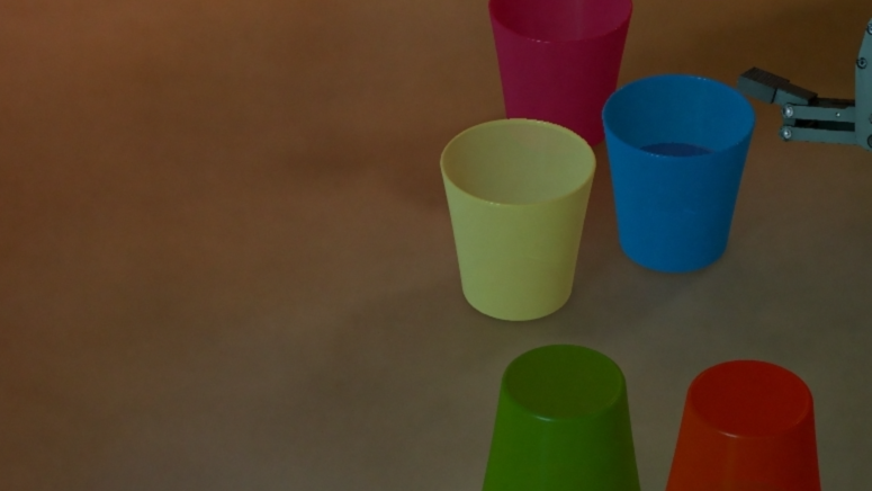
At full length, the blue plastic cup @ (x=655, y=166) measures close to 10 cm.
From one end to the other, the yellow plastic cup @ (x=513, y=201) is roughly 10 cm.
The estimated distance from the green plastic cup @ (x=583, y=458) to the blue plastic cup @ (x=655, y=166) is 22 cm.
To grasp the blue plastic cup @ (x=655, y=166), the gripper must open about 7 cm.
To grasp the yellow plastic cup @ (x=513, y=201), the gripper must open about 7 cm.
The depth of the blue plastic cup @ (x=655, y=166) is 152 cm.
